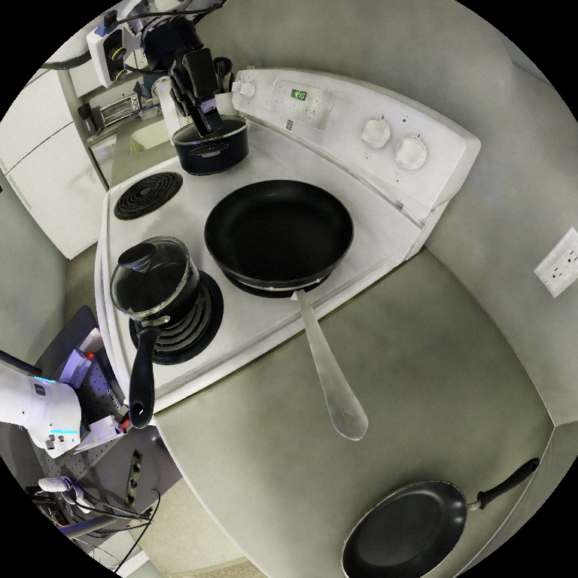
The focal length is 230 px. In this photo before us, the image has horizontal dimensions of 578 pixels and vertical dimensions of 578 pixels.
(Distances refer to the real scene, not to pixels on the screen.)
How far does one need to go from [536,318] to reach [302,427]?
470 mm

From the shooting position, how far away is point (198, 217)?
489 mm

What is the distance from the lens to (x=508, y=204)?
0.237 metres

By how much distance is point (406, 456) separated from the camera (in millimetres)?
243

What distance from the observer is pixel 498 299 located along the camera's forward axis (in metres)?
0.326

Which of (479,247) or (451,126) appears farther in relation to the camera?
(479,247)

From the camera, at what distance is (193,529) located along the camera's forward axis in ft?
2.188

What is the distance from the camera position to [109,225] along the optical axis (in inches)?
19.28

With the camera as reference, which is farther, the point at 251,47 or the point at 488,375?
the point at 251,47

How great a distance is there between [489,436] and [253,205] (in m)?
0.668

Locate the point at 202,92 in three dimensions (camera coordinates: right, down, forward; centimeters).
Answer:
(-9.5, -21.4, 17.3)

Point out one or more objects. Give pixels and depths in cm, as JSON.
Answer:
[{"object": "black large pot", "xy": [213, 156], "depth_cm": 51.5}, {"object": "stove knob", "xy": [410, 149], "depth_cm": 25.5}, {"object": "black wide pan", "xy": [250, 234], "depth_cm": 43.3}, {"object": "black frying pan", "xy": [418, 505], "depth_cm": 19.1}]

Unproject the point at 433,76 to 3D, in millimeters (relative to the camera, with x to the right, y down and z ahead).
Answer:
(246, -362, 213)

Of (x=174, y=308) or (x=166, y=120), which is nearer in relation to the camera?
(x=174, y=308)

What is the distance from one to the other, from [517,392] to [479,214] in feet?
1.215

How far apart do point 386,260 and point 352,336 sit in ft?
0.595

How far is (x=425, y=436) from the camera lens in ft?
0.838

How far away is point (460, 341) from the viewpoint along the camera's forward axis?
0.334m
